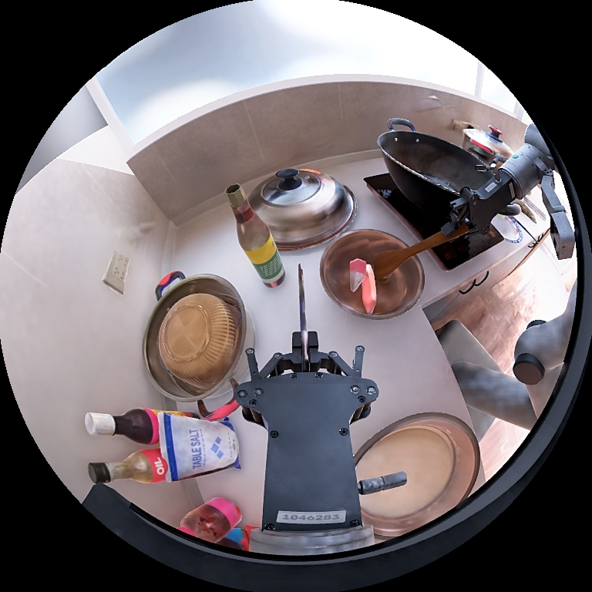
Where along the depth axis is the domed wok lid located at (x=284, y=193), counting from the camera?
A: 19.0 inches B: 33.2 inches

A

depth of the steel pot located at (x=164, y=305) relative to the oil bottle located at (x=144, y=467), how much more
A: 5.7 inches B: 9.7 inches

B

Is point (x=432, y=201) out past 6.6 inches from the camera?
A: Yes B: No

A

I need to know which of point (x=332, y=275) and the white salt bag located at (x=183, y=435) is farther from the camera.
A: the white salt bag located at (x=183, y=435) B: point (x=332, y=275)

B

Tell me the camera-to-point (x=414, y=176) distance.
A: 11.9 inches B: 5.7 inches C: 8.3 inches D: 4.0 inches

A

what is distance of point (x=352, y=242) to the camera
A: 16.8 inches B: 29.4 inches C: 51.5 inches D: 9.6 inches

A

